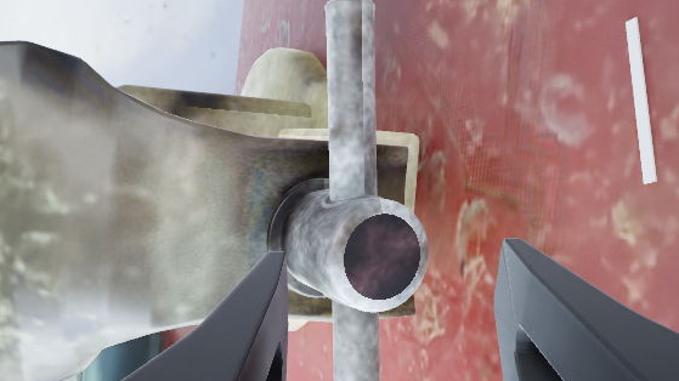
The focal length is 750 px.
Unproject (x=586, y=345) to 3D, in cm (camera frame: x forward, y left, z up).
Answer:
(8.2, -2.7, -1.7)

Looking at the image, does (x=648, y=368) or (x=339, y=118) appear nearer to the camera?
(x=648, y=368)

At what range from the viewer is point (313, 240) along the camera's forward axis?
7.42 inches

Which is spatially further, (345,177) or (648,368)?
(345,177)

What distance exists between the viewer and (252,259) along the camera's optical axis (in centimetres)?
20.8

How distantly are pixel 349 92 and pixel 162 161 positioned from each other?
2.10 inches

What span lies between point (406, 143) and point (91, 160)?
0.385 feet

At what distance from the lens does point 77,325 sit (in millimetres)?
203

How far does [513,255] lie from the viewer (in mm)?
111

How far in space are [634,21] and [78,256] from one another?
154 mm

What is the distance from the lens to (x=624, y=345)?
0.248 feet

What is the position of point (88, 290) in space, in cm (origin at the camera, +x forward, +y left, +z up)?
(19.8, 6.6, -2.6)

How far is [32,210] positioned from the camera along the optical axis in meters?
0.198

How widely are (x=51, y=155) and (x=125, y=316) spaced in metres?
0.047

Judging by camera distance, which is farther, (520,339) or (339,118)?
(339,118)

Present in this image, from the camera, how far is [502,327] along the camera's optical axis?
0.118 metres

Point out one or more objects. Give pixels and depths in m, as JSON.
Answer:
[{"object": "white strip", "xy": [634, 40], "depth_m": 0.186}]

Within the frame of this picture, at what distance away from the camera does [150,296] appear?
202mm
